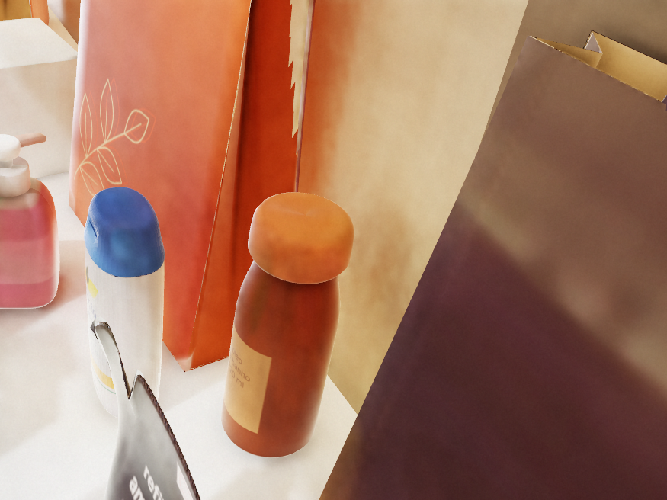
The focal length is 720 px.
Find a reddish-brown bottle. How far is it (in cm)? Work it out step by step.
Position in the image: (274, 310)
Edges: (229, 353), (327, 371)
Size in the image = √((327 - 229)² + (371 - 353)²) = 100 px
Real size ≈ 5.5 cm
Distance = focal length × real size / size in the image = 720 × 5.5 / 100 = 39.6 cm
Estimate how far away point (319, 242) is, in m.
0.338
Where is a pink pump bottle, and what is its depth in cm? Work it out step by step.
Position in the image: (1, 208)
Edges: (4, 134), (17, 308)
Size in the image = √((17 - 4)² + (308 - 134)²) = 174 px
Real size ≈ 11.8 cm
Distance = focal length × real size / size in the image = 720 × 11.8 / 174 = 48.8 cm
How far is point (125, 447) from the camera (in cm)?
28.0
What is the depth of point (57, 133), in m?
0.615
